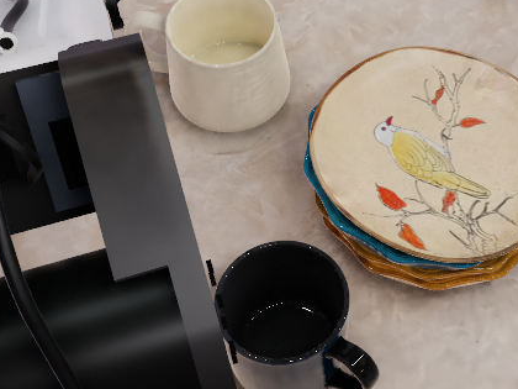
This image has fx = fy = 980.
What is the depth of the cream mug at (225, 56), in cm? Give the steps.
Real span ≈ 10.3 cm
Edge pixels: (169, 80), (280, 34)
Apparent span = sqrt((280 - 169)^2 + (80 - 34)^2) = 120 px
Distance from the camera = focal length * real span / apparent span = 980 * 10.3 / 120 = 84.1 cm
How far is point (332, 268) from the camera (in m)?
0.670
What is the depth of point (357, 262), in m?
0.767
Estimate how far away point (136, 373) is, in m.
0.290
